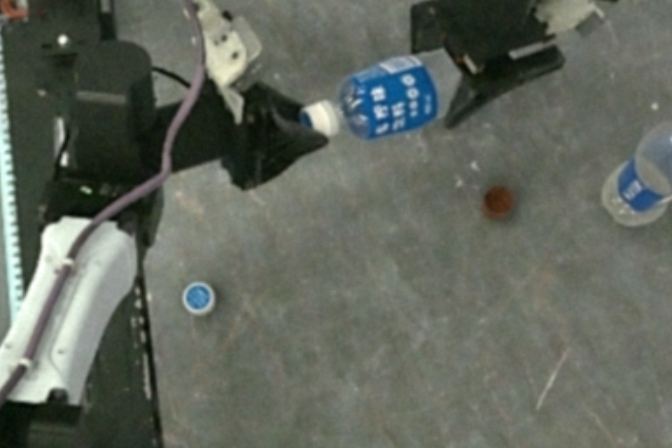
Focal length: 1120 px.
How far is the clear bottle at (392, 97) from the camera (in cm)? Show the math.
Actual size ≈ 6.8 cm
Opposite edges: (381, 61), (404, 132)
Size in pixels = √((404 − 381)² + (132 − 61)²) = 75 px
Depth = focal length × actual size / size in pixels = 1120 × 6.8 / 75 = 101.5 cm
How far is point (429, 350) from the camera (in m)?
1.121
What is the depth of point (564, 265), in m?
1.144
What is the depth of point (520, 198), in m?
1.158
